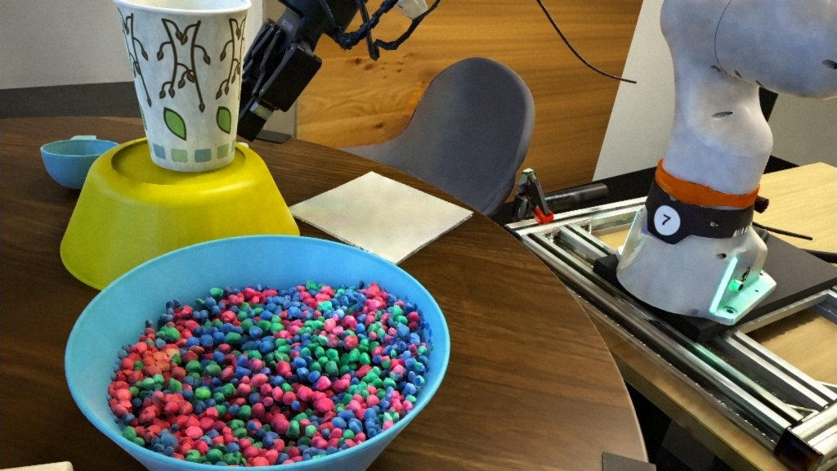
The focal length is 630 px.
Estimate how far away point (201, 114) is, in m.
0.431
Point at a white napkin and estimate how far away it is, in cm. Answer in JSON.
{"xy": [360, 204], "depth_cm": 57.2}
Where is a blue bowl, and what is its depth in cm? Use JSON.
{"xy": [123, 319], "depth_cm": 32.1}
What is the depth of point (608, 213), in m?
1.064
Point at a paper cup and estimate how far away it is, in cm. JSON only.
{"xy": [177, 70], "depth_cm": 40.9}
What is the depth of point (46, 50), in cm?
166.1
